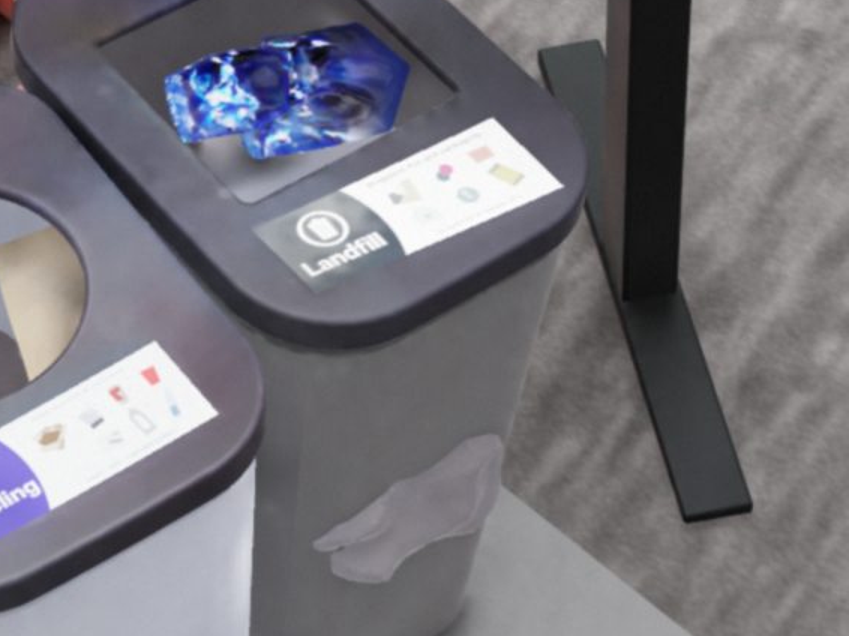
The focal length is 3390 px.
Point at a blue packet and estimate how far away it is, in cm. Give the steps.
Pixel: (303, 72)
Edge pixels: (169, 113), (407, 74)
Apparent size = sqrt((407 - 169)^2 + (113 - 74)^2) = 241 px
Actual size: about 18.3 cm
Depth = focal length * actual size / apparent size = 3390 * 18.3 / 241 = 257.4 cm
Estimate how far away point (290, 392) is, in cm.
236.6
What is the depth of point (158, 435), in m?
2.232
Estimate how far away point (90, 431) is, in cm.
223.7
